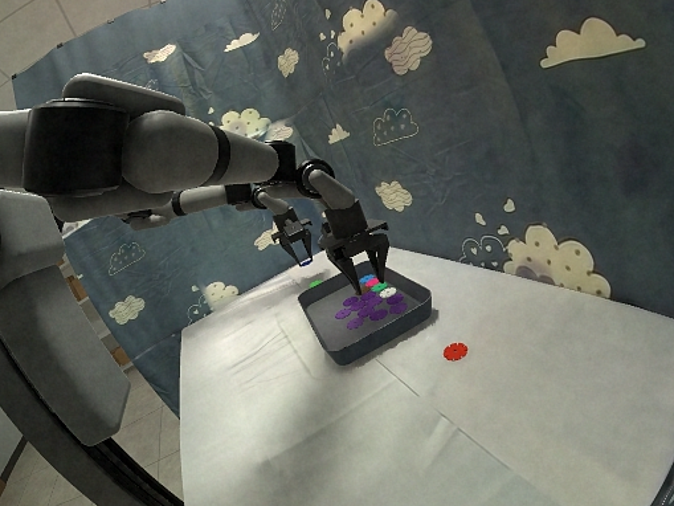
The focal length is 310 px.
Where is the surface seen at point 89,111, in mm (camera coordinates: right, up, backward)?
(-159, 95, -137)

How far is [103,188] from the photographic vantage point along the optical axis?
0.169m

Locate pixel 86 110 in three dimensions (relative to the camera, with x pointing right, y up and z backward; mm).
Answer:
(-160, 95, -135)

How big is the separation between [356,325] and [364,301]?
0.076m

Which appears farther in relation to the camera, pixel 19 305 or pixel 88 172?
pixel 19 305

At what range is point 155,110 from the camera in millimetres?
193

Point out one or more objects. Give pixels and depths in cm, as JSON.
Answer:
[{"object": "dark grey storage tray", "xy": [352, 347], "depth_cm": 40.6}]

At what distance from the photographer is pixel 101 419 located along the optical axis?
30.6cm

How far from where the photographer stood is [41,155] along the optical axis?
0.409 feet

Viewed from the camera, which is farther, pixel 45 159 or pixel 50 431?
pixel 50 431

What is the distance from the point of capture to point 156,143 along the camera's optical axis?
185 millimetres

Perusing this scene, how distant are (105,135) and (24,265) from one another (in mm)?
294

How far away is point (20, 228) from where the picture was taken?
255mm

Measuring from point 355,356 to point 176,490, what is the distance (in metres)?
1.422

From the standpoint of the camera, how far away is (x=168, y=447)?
1.347 meters

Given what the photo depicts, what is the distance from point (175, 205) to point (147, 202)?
519 millimetres

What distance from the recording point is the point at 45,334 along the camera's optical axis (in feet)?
0.890

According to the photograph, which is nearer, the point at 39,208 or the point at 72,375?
the point at 72,375
